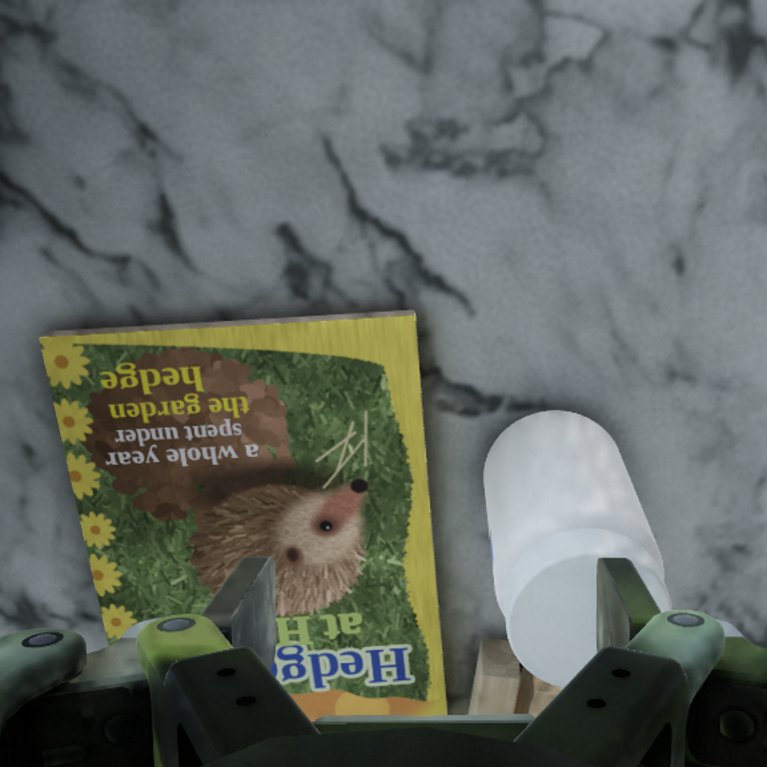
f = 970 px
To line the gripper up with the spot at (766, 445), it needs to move 11.8 cm to the right.
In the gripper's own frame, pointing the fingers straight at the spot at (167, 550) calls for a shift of 10.4 cm to the left and 4.0 cm down.
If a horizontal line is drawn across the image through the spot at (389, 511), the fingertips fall below it.
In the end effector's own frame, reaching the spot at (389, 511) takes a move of 2.1 cm to the left, 2.5 cm down and 15.2 cm forward.
